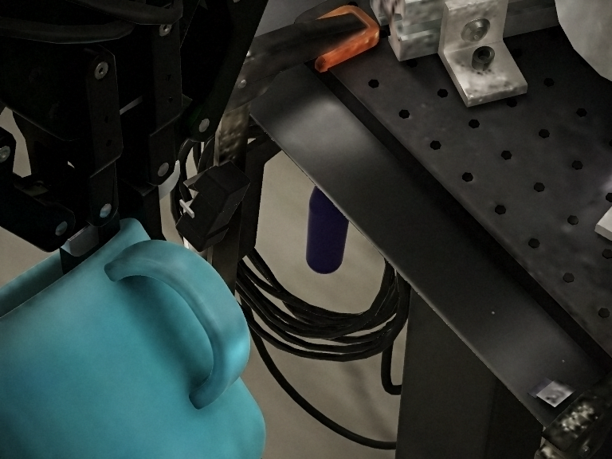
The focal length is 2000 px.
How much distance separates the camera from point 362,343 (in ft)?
3.823

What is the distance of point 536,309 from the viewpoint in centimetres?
96.0

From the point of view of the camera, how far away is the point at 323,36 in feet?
3.332

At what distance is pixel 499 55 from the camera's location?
3.390ft

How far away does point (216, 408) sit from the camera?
591mm

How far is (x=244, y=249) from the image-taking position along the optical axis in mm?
1141

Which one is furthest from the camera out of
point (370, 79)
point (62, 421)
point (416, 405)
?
point (416, 405)

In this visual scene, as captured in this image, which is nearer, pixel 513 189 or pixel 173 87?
pixel 173 87

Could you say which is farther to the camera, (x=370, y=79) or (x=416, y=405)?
(x=416, y=405)

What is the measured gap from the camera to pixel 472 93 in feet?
3.333

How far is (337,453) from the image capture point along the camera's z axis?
178.8 centimetres

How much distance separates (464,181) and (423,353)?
15.8 cm

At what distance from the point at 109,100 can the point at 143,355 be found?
75mm

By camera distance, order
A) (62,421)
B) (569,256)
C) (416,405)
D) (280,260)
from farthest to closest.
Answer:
(280,260), (416,405), (569,256), (62,421)

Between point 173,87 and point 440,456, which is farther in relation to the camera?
point 440,456

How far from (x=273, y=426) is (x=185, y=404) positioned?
122.7 centimetres

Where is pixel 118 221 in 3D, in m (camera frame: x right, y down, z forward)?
(-0.057, -0.003, 0.608)

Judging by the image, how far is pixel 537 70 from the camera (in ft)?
3.405

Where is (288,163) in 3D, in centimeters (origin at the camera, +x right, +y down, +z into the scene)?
(-1.7, -6.6, 200.6)

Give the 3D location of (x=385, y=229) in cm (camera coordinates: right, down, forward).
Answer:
(3.9, 0.0, 98.7)

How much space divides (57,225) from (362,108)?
456 mm

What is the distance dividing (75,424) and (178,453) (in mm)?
32

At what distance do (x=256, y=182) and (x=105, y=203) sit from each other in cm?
50.9
